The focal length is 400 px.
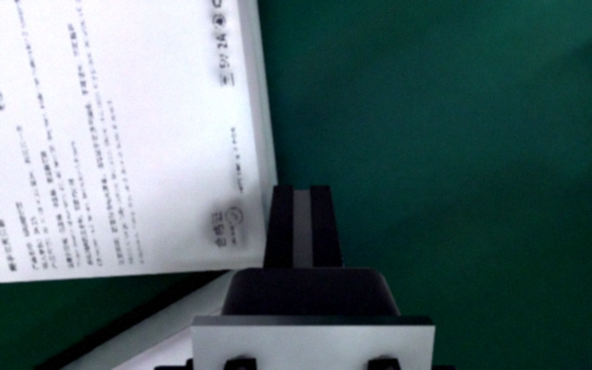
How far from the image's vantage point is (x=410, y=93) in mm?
176

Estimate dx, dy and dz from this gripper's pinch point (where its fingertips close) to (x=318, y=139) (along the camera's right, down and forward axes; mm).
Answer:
(9, -33, 47)

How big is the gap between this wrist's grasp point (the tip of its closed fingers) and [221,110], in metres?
0.05

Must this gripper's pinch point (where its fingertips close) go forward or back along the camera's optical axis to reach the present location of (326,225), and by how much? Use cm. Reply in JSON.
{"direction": "back", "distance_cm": 2.3}

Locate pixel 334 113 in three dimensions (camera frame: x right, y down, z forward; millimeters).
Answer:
(17, -32, 181)

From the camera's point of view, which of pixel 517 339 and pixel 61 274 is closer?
pixel 61 274

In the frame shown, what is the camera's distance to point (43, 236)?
158 millimetres

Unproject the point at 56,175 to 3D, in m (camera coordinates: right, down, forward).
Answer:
(-0.090, -0.004, 0.152)

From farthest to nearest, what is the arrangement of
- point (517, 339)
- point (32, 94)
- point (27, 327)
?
1. point (27, 327)
2. point (517, 339)
3. point (32, 94)

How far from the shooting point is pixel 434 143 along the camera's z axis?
0.18 metres

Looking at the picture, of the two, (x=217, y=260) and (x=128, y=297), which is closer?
(x=217, y=260)

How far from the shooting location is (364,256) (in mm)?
195

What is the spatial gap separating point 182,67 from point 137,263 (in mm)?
77

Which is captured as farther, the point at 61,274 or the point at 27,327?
the point at 27,327

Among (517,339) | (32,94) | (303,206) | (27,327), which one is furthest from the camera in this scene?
(27,327)

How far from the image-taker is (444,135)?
0.18 metres

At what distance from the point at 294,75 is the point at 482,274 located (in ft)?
0.42

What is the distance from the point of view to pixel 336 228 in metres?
0.11

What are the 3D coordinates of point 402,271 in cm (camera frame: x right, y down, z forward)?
(5.2, 4.2, 19.6)

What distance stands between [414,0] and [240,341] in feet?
0.54

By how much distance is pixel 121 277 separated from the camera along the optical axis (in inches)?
8.23

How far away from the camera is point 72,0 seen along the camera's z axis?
0.14m

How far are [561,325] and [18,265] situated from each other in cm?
24.6

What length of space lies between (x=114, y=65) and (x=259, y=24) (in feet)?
0.21

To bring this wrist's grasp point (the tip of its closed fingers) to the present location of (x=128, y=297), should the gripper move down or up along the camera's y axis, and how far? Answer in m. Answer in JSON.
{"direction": "down", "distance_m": 0.047}

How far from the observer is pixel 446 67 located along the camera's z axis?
17.2cm

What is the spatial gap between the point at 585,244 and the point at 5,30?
25.3 cm
